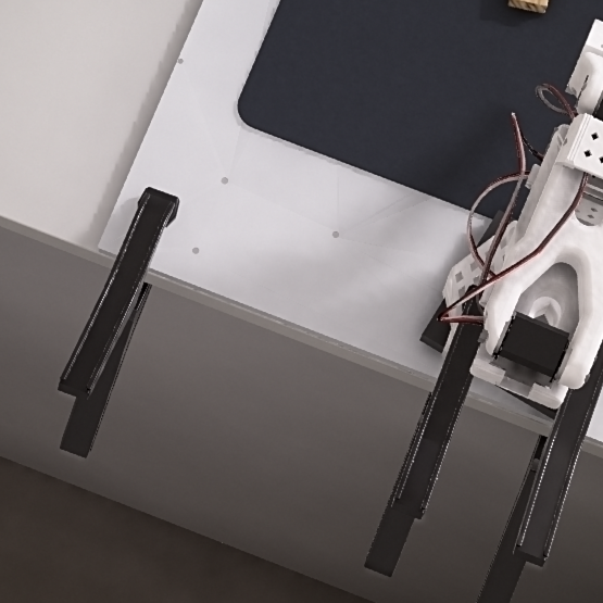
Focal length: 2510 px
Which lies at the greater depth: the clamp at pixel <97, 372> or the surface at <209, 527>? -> the surface at <209, 527>
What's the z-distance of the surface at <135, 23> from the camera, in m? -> ~1.48 m
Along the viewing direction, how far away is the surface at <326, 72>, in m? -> ~1.47 m
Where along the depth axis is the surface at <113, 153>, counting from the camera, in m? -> ~1.45 m
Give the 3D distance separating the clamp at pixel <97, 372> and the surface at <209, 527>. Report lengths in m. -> ~0.71 m
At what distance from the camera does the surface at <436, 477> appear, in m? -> ~1.33 m
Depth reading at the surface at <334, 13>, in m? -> ~1.48 m
